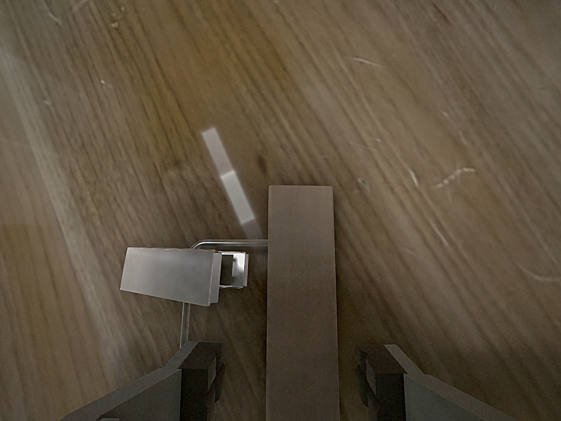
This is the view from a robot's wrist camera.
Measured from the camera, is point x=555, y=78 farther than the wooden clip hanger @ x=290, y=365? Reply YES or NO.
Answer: YES
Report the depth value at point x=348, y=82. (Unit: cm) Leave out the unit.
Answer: 9.8
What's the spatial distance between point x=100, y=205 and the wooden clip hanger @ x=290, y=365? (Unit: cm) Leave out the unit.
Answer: 11.6
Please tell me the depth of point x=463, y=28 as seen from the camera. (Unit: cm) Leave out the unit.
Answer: 9.9
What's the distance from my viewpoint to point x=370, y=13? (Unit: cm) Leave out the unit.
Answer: 10.1
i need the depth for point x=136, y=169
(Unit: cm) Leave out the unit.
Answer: 9.8
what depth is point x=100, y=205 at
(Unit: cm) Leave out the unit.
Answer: 9.7
